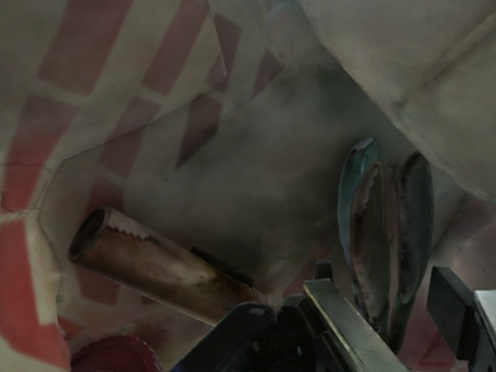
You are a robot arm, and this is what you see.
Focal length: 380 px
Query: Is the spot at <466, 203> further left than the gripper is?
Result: no
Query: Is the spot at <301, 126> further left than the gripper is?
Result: yes
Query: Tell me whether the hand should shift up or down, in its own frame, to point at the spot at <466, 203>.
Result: up
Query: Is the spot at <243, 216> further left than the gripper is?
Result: yes
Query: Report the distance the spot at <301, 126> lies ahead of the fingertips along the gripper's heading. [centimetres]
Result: approx. 2.4 centimetres
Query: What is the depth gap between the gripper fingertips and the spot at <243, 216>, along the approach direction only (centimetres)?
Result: approx. 1.9 centimetres
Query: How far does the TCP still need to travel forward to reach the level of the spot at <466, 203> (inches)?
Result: approx. 3.6 inches
